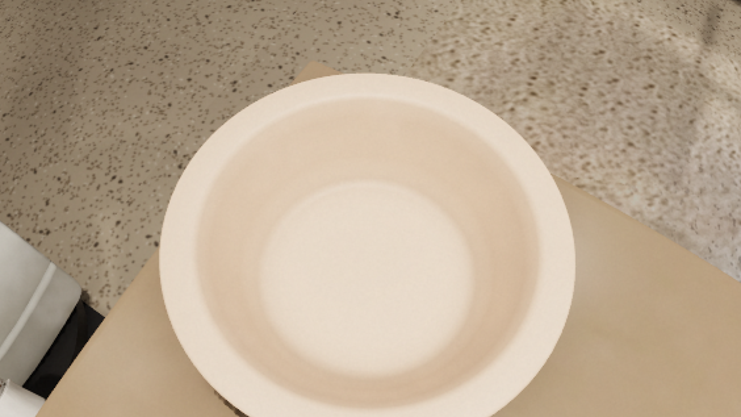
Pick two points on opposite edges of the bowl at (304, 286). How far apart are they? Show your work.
True span: about 15.6 cm
Edges: (158, 262), (575, 262)
Apparent span = 575 - 158 = 417 px
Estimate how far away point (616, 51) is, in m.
1.458
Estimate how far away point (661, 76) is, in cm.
141.9
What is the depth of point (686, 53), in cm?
145.6
